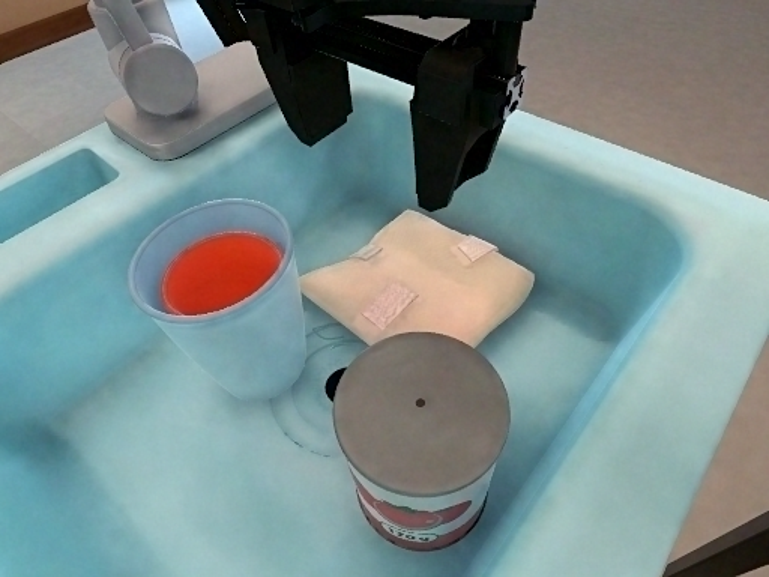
- Does the blue cup at [254, 359] fit in 2.5 cm of space side to side?
A: Yes B: No
- B
- Please work out how wide the cylindrical container is.
A: 2.6 cm B: 11.7 cm C: 7.1 cm D: 4.3 cm
- D
- Can you tell me whether the cloth pouch or the blue cup at [254, 359] is closer to the camera?
A: the blue cup B: the cloth pouch
- A
- Figure out the length of the blue cup at [254, 359].
A: 3.6 cm B: 13.6 cm C: 7.0 cm D: 26.6 cm
- C
